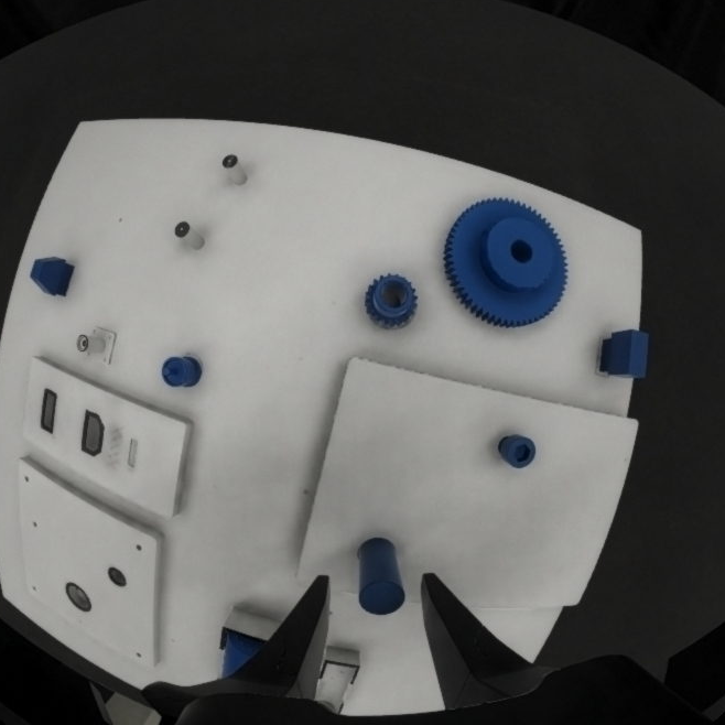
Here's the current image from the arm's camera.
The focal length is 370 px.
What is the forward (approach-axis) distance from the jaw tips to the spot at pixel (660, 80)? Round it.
5 inches
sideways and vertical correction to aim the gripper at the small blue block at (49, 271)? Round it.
7 inches to the left, then 5 inches up
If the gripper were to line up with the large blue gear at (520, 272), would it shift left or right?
right
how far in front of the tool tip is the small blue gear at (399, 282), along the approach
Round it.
2 inches
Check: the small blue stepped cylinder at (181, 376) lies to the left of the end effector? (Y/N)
Y
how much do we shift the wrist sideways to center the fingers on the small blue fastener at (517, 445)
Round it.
2 inches to the right
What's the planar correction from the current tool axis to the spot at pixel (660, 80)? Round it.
11 inches to the right, then 12 inches up
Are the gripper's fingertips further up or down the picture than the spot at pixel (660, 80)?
down
